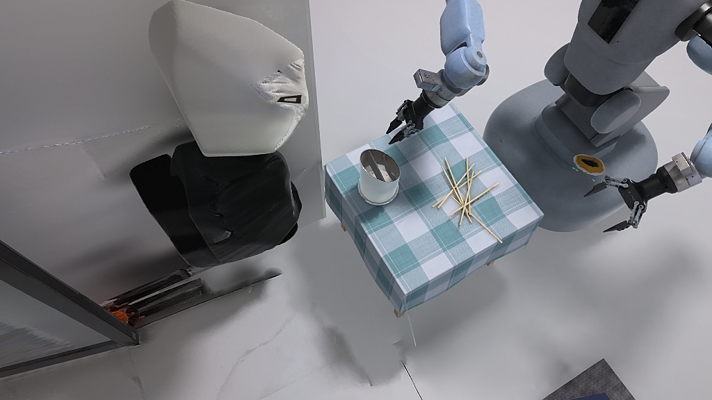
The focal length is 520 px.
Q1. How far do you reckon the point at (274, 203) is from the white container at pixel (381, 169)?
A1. Approx. 1.2 feet

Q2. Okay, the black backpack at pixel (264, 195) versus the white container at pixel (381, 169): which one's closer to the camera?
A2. The black backpack

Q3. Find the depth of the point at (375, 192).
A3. Approx. 4.8 feet

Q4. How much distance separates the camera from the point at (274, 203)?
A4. Approx. 4.5 feet

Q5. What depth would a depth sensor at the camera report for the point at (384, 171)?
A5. Approx. 5.1 feet

